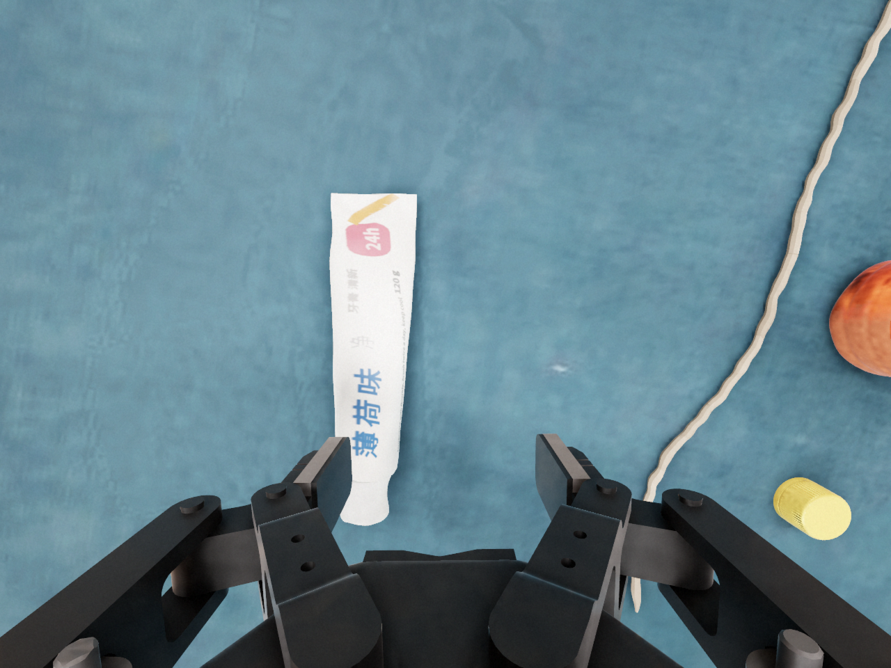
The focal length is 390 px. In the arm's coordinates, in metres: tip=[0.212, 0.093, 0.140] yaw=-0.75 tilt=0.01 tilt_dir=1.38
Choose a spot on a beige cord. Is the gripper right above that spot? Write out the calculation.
Beige cord: pixel (846, 104)
Where the gripper would land: (445, 394)
Offset right in the picture ≈ 0.220 m
Offset up in the picture ≈ 0.160 m
Picture right, in the arm's axes = (cos(yaw), sin(yaw)) = (cos(-0.75), sin(-0.75)) = (0.732, -0.682)
Picture up, in the arm's axes = (-sin(yaw), cos(yaw)) = (0.682, 0.732)
Move = offset right * picture right + offset up * picture up = 0.220 * (0.732, -0.682) + 0.160 * (0.682, 0.732) = (0.270, -0.033) m
Goal = tip + move = (0.212, 0.093) + (0.270, -0.033) = (0.482, 0.060) m
Length of the move = sqrt(0.270^2 + (-0.033)^2) = 0.272 m
Lined up (within 0.02 m)? 0.272 >= 0.02, so no
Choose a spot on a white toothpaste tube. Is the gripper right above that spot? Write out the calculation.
White toothpaste tube: pixel (385, 275)
Where the gripper would land: (445, 394)
Offset right in the picture ≈ -0.033 m
Offset up in the picture ≈ 0.072 m
Picture right, in the arm's axes = (cos(yaw), sin(yaw)) = (cos(-0.75), sin(-0.75)) = (0.732, -0.682)
Picture up, in the arm's axes = (-sin(yaw), cos(yaw)) = (0.682, 0.732)
Move = offset right * picture right + offset up * picture up = -0.033 * (0.732, -0.682) + 0.072 * (0.682, 0.732) = (0.025, 0.075) m
Goal = tip + move = (0.212, 0.093) + (0.025, 0.075) = (0.237, 0.168) m
Length of the move = sqrt(0.025^2 + 0.075^2) = 0.079 m
Lined up (within 0.02 m)? 0.079 >= 0.02, so no
